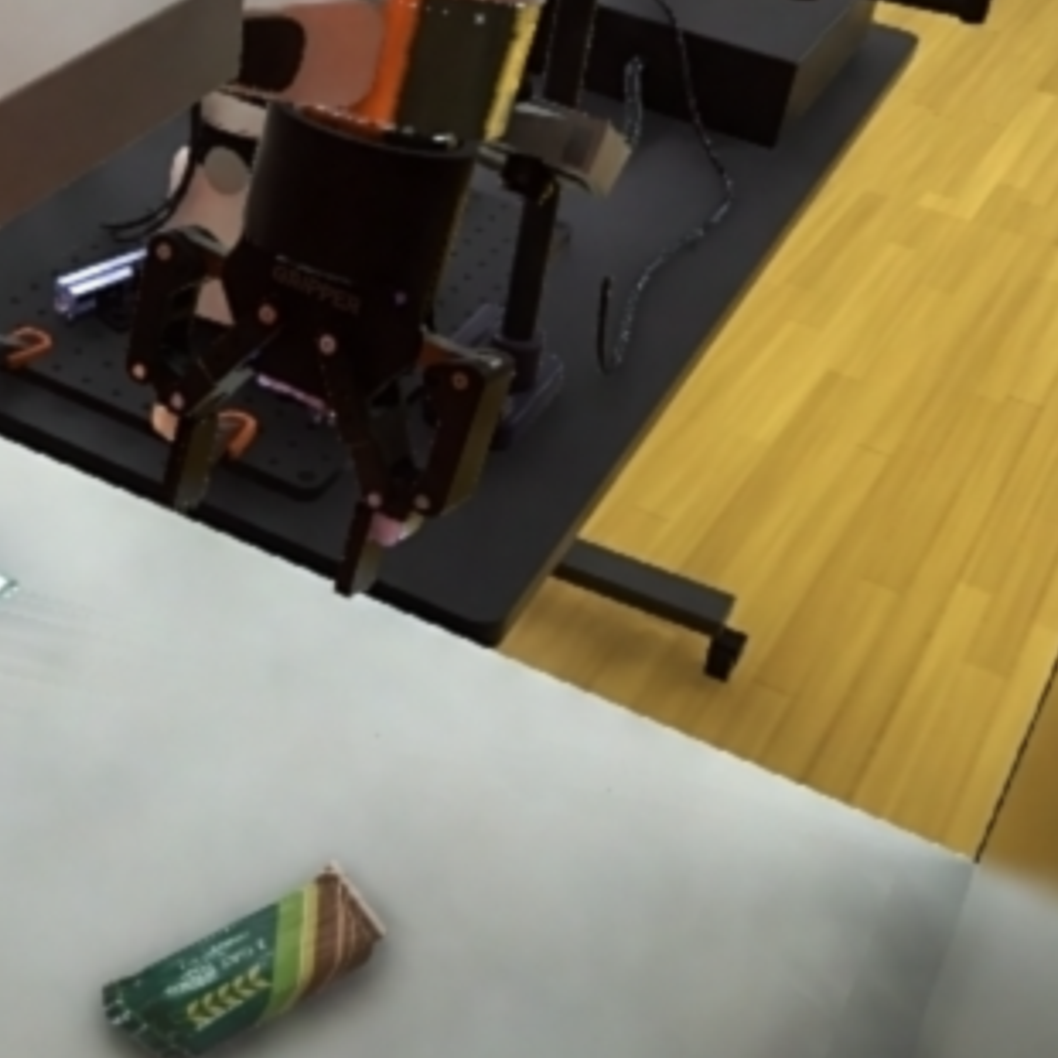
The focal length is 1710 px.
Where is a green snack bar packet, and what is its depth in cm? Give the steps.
Pixel: (254, 947)
Endpoints: (126, 1033), (370, 904)
Size in pixels = √((370 − 126)² + (1033 − 904)²) = 276 px
Actual size ≈ 12.9 cm
Distance from the camera = focal length × actual size / size in pixels = 1710 × 12.9 / 276 = 79.9 cm
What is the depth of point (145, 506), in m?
1.066
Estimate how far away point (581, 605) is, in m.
2.402
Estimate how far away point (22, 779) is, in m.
0.862
